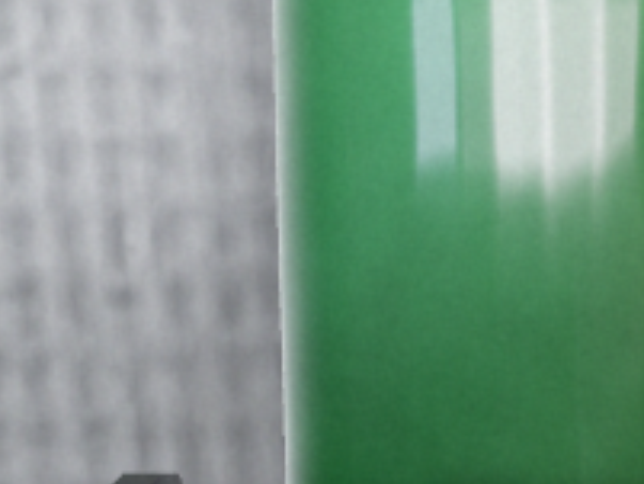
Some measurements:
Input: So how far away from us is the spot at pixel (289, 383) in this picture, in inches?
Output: About 6.4 inches.
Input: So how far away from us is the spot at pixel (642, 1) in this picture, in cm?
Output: About 13.3 centimeters.
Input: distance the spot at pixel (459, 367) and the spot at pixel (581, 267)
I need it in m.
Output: About 0.017 meters.
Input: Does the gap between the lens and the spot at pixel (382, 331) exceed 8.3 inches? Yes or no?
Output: No.
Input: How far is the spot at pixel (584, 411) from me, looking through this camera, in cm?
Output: About 13.9 centimeters.
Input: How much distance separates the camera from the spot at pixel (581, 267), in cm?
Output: About 13.7 centimeters.
